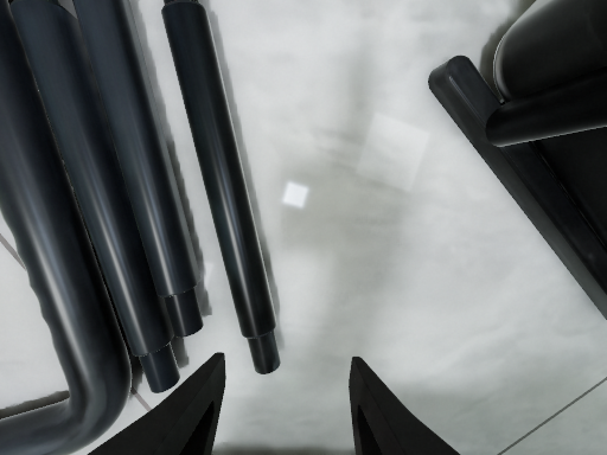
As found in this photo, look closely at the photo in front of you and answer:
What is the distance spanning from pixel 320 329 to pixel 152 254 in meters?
0.149

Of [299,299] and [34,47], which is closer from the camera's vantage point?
[34,47]

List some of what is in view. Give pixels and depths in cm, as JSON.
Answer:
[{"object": "black support pole", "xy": [230, 209], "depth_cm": 20.1}]

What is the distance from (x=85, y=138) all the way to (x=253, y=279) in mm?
138

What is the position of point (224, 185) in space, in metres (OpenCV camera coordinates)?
(-0.053, -0.028, 0.198)

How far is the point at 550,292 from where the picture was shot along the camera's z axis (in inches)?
11.52

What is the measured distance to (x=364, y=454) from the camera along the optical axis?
86mm

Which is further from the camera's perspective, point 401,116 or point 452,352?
point 452,352

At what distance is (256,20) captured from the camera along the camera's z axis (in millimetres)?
211

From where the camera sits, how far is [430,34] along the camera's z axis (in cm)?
23.4

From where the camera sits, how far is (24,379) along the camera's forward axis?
8.69 inches

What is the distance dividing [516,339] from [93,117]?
15.94 inches

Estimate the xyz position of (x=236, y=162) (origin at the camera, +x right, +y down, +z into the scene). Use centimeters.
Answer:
(-4.6, -4.5, 20.3)

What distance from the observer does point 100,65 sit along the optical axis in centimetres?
17.6

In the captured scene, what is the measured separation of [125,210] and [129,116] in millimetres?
60

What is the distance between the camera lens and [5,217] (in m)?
0.175

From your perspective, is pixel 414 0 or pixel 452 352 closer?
pixel 414 0

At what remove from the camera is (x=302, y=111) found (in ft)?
0.742
